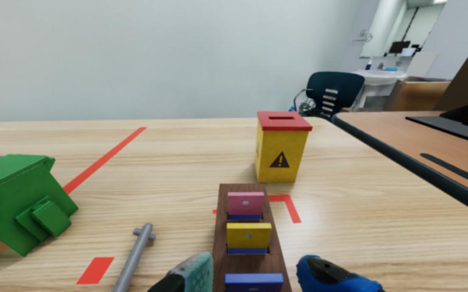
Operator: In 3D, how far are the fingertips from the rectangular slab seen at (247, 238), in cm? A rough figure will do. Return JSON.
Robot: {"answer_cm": 1}
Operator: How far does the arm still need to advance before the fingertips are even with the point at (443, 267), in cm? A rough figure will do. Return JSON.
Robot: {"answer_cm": 5}
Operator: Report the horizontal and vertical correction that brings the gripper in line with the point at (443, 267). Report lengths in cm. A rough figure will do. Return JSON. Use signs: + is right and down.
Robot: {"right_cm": 18, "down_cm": 5}
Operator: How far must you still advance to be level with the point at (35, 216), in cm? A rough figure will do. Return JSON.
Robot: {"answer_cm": 6}
